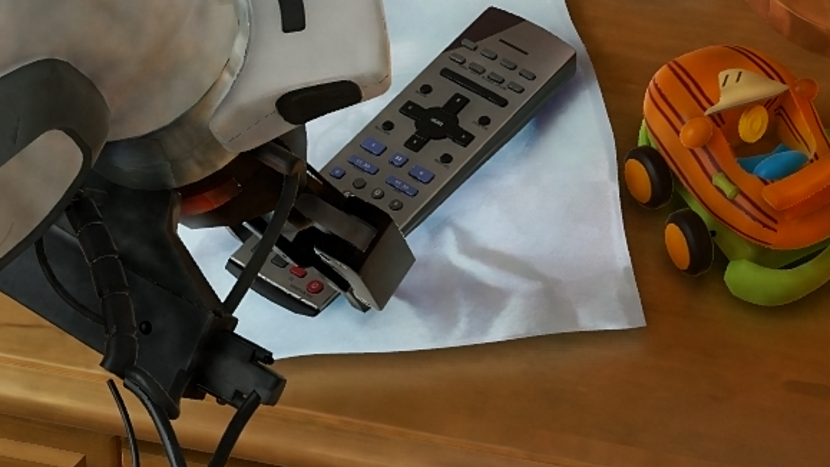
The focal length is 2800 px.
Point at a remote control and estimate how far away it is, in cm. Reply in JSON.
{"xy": [435, 136], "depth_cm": 124.9}
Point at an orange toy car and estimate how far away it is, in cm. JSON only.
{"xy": [710, 138], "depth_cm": 120.7}
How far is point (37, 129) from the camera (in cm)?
92.7
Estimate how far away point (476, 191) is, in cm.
124.7
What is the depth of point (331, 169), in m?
1.24
